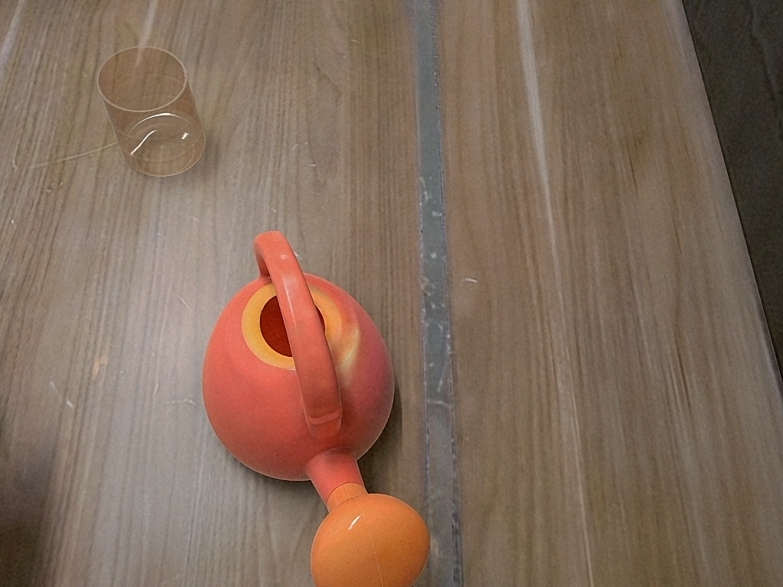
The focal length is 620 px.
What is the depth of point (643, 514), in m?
0.422
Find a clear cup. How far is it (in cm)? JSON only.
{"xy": [141, 91], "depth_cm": 47.9}
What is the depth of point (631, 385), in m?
0.459
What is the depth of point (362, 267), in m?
0.472
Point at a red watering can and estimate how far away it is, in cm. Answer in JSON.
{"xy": [284, 414], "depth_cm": 33.3}
